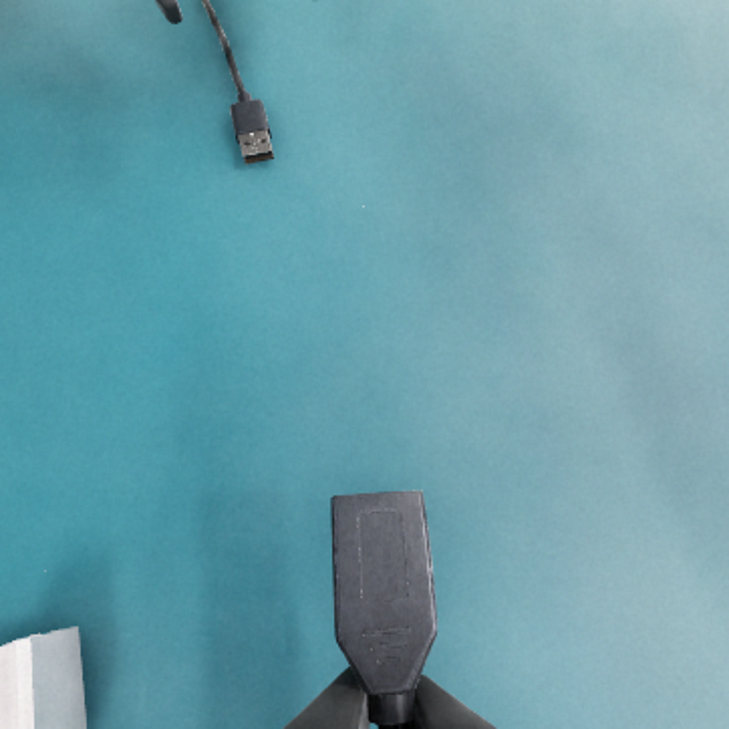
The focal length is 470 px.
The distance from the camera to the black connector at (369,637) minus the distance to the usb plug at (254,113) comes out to -10.4cm.
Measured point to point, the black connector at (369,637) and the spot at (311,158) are 16.7cm apart.
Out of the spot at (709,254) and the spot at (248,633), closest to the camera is the spot at (248,633).
